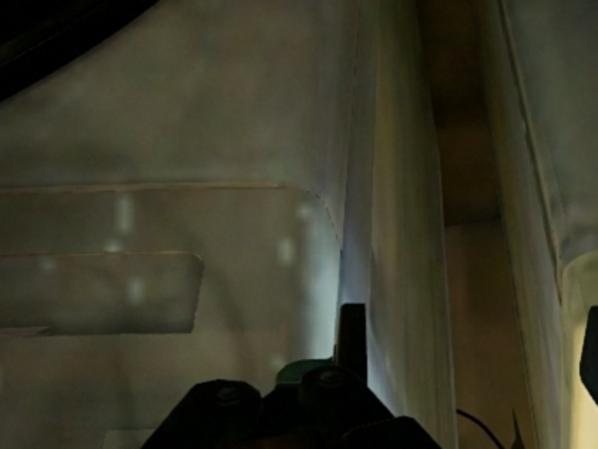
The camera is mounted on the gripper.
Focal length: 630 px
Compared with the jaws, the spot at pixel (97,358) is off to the left.
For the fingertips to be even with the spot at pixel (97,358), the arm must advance 4 cm.
